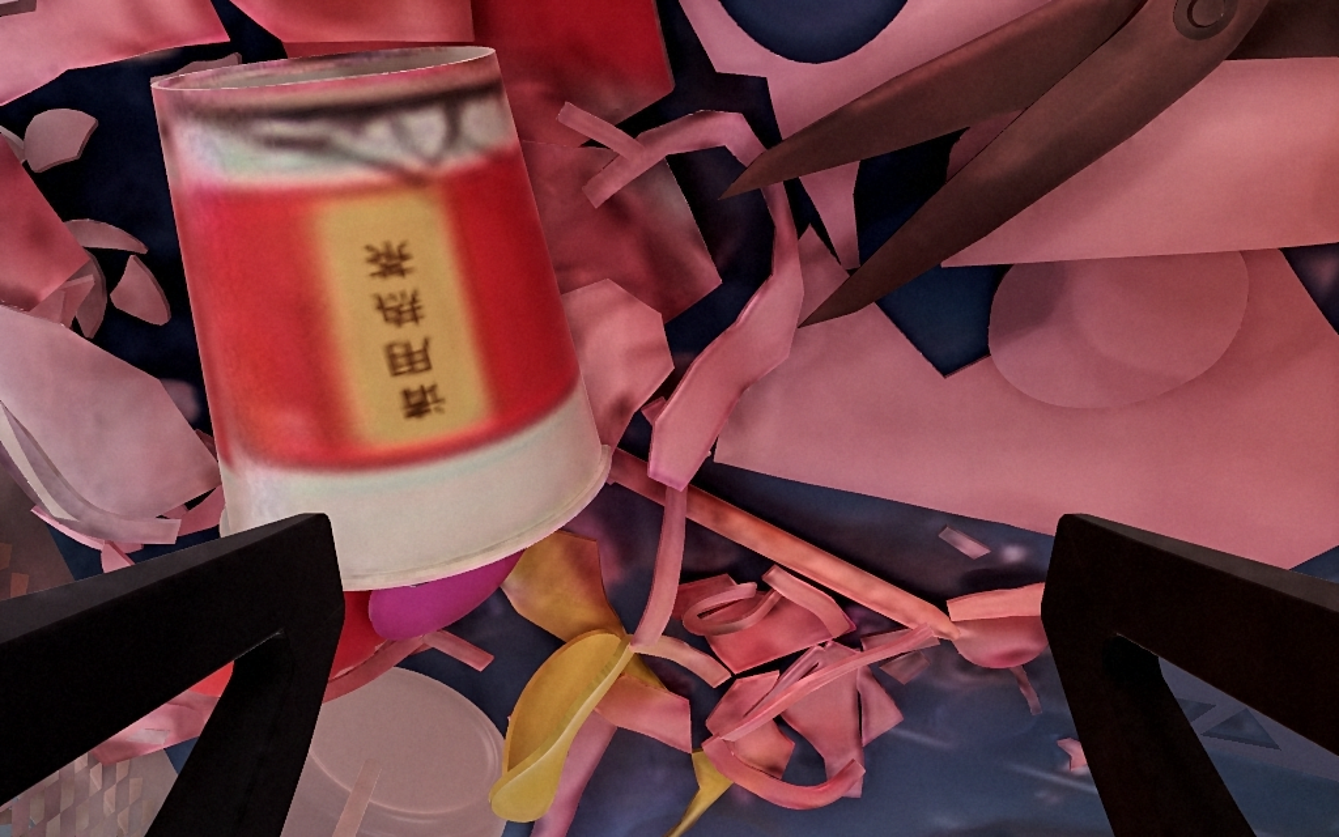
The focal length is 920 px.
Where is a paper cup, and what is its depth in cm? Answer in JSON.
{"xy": [284, 186], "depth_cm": 13.7}
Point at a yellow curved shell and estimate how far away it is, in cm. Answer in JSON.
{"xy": [586, 672], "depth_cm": 26.3}
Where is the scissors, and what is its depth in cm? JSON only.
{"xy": [1130, 67], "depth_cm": 16.4}
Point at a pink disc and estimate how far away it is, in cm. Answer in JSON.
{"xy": [1040, 318], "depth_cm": 20.1}
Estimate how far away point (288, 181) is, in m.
0.14
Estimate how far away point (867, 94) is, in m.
0.17
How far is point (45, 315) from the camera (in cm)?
20.0
